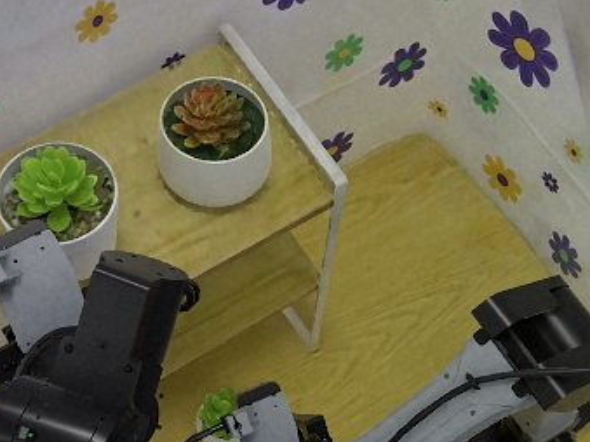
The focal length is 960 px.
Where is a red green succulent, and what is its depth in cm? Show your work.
Location: (211, 117)
Opposite edges: (214, 77), (214, 206)
Span in pixels = 206 - 77 = 129 px
True span ≈ 11.1 cm
Depth = focal length · true span / span in pixels = 960 · 11.1 / 129 = 82.6 cm
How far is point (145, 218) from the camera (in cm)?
82.9
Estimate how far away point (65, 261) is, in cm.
65.8
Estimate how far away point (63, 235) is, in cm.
72.9
